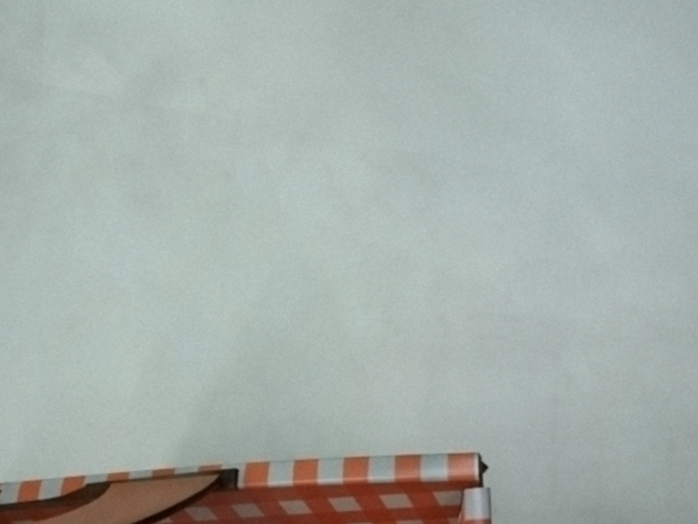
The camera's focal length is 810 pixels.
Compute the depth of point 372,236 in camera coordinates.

about 11.9 in

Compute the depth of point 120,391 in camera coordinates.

about 12.3 in

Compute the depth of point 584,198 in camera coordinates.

about 10.9 in

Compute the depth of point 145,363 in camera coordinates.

about 12.3 in

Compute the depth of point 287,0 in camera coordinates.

about 15.2 in

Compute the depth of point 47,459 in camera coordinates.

about 12.1 in

